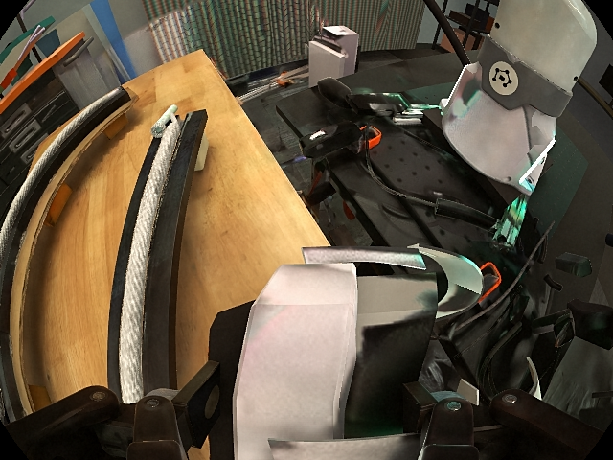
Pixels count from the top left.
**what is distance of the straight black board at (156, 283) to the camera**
18.0 cm

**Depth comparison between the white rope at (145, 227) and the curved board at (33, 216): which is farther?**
The curved board

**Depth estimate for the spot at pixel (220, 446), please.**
7.2 cm

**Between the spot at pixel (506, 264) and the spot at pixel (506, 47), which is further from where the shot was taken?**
The spot at pixel (506, 264)

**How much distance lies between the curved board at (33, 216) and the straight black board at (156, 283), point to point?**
31.8 cm

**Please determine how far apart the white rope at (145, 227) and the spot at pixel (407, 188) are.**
27.7 cm

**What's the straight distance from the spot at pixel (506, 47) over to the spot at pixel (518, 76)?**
3.2 cm

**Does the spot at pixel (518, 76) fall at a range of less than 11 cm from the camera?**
No

